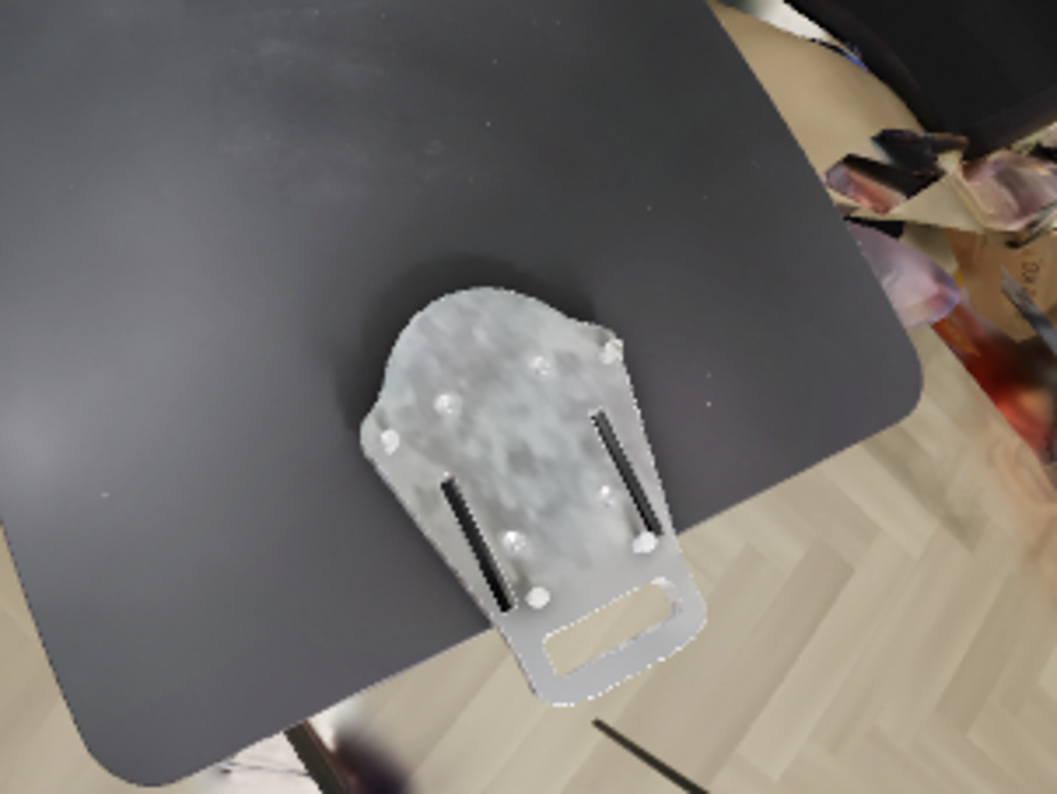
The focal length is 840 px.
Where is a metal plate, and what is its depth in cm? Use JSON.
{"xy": [530, 445], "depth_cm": 54.3}
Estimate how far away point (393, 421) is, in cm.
51.8
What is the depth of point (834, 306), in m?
0.664
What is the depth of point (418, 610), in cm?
52.0
